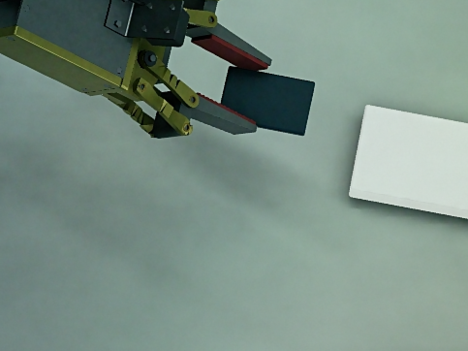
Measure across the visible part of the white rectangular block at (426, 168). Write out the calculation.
True size ≈ 6.9 cm
Edges: (419, 209), (436, 117)
Size in pixels = √((436 − 419)² + (209 − 117)²) = 94 px
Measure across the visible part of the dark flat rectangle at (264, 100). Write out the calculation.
True size ≈ 6.2 cm
Edges: (222, 92), (309, 109)
Size in pixels = √((309 − 222)² + (109 − 92)²) = 89 px
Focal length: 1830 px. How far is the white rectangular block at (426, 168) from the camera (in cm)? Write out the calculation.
Depth = focal length × true size / size in pixels = 1830 × 6.9 / 94 = 134.3 cm
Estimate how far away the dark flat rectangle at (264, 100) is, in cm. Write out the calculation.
Depth = focal length × true size / size in pixels = 1830 × 6.2 / 89 = 127.5 cm
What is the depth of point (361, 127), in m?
1.348
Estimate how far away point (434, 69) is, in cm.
138.9
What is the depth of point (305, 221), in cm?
134.9
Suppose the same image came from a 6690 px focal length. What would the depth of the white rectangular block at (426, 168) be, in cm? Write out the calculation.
Depth = focal length × true size / size in pixels = 6690 × 6.9 / 94 = 491.1 cm
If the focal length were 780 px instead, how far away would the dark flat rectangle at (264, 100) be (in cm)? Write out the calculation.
Depth = focal length × true size / size in pixels = 780 × 6.2 / 89 = 54.3 cm
